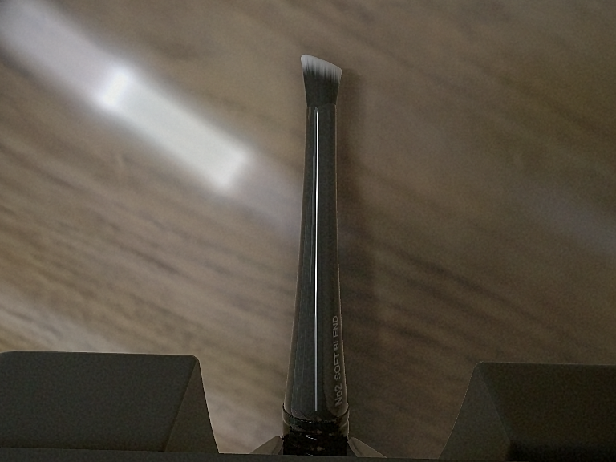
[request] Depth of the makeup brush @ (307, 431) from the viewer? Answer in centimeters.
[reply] 14.3cm
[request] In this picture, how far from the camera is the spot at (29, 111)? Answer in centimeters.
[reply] 15.7cm
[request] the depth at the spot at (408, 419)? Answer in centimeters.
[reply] 17.4cm
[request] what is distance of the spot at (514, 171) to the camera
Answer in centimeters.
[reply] 15.8cm
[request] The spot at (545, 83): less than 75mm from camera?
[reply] no
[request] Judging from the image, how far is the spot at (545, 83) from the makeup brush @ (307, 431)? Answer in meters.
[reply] 0.107m
